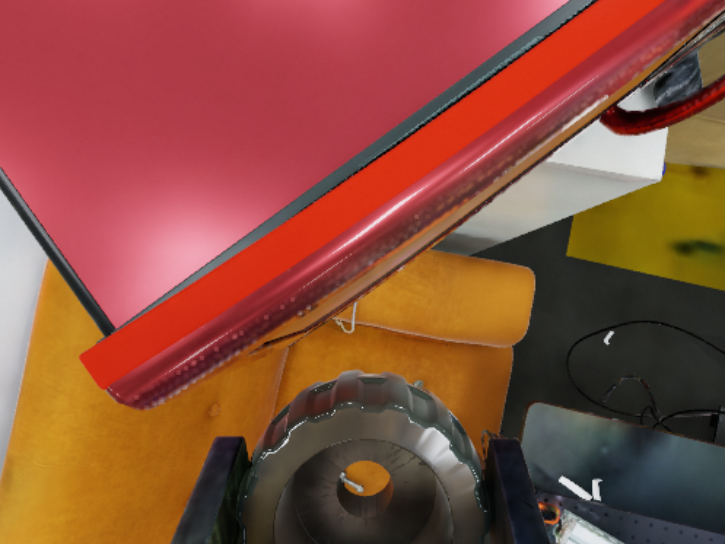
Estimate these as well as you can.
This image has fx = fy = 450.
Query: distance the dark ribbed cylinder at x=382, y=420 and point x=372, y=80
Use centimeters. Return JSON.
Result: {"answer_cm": 11.9}
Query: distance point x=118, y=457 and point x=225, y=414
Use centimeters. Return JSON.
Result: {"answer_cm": 19.7}
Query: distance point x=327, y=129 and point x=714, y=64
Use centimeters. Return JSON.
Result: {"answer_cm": 111.2}
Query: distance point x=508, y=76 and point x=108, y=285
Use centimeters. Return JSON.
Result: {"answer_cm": 15.9}
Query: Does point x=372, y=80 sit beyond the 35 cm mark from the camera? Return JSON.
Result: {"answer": false}
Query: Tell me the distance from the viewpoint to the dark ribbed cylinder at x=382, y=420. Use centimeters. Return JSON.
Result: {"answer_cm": 10.1}
